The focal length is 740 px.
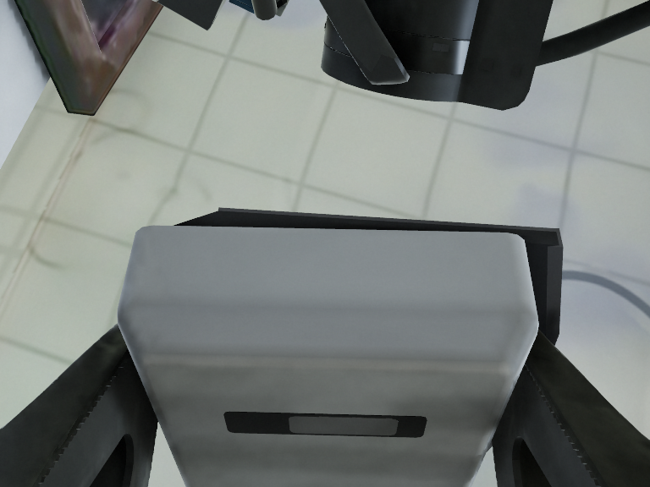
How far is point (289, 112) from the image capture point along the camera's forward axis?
43.5 centimetres

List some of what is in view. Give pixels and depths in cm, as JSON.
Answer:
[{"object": "grey chalkboard eraser", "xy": [293, 387], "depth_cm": 9.1}]

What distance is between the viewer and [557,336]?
0.118 m

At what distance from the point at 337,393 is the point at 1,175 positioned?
0.380 m

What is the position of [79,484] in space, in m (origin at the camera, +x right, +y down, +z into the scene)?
(-0.029, 0.028, 0.087)

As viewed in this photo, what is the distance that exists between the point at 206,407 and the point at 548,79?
384mm

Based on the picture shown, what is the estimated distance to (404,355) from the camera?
87 mm

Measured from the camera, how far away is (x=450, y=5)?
22.1 cm

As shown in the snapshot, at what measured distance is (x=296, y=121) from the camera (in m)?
0.432

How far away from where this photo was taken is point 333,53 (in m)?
0.242

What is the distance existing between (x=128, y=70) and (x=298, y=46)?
10.4cm

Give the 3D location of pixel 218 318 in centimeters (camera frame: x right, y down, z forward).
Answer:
(-1.3, 0.9, 8.9)

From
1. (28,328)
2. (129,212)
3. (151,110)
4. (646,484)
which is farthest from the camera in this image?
(151,110)

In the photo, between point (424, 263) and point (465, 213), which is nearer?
point (424, 263)

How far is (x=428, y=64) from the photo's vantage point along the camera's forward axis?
22.8 centimetres

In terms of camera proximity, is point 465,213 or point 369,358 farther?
point 465,213

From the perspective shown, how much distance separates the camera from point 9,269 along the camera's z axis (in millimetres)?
395
